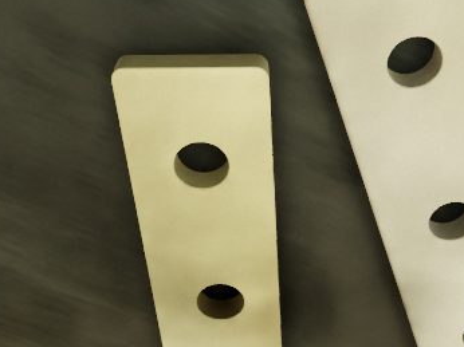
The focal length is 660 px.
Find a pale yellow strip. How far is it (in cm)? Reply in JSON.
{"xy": [179, 206], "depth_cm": 13.3}
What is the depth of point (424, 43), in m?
0.124
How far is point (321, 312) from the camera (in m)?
0.159
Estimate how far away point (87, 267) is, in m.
0.151
